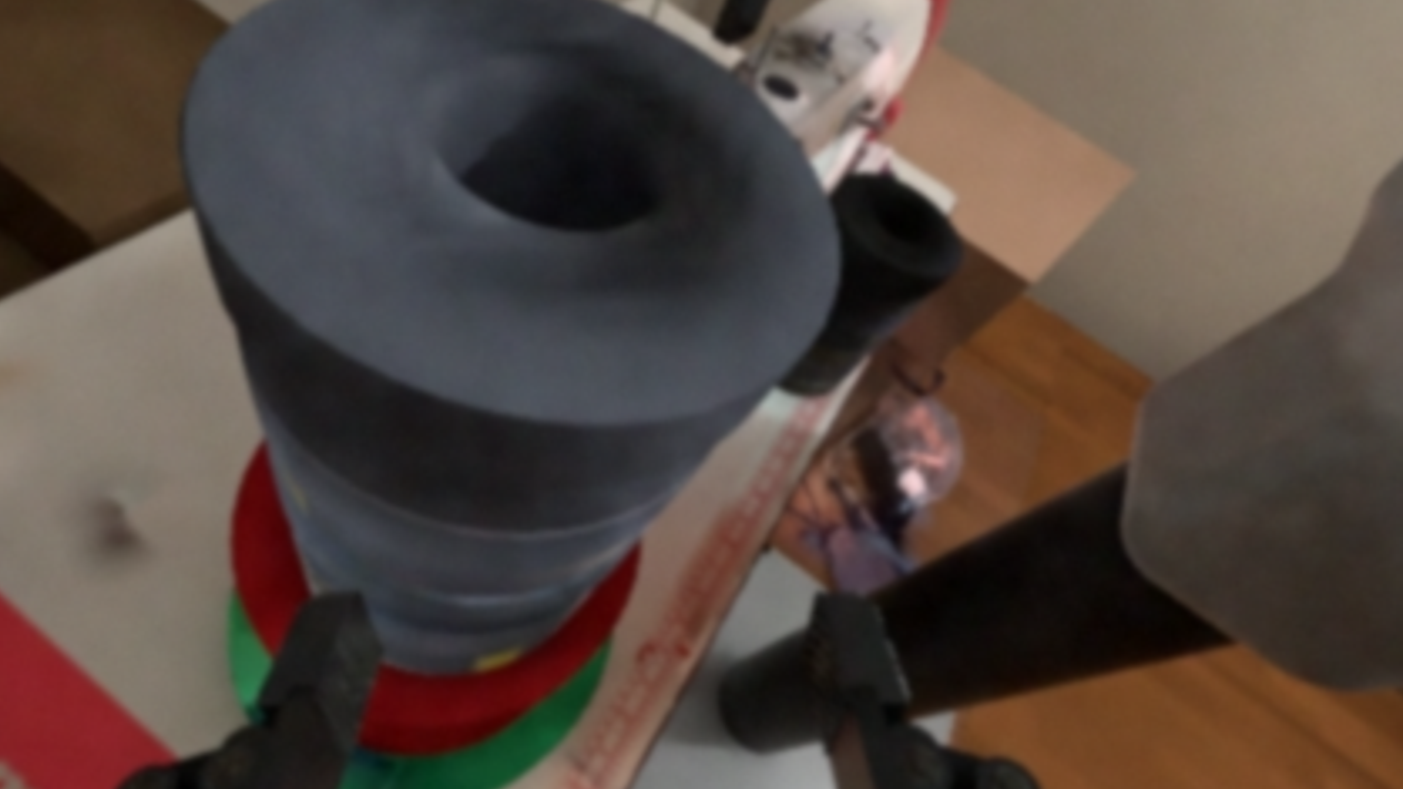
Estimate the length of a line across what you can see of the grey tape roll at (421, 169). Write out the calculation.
Physical span ~ 12.3 cm
Opposite edges: (245, 373), (825, 193)
Span in the image = sqrt((825 - 245)**2 + (373 - 193)**2) = 607 px
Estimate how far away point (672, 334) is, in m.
0.117
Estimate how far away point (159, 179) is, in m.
0.566
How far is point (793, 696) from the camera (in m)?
0.796
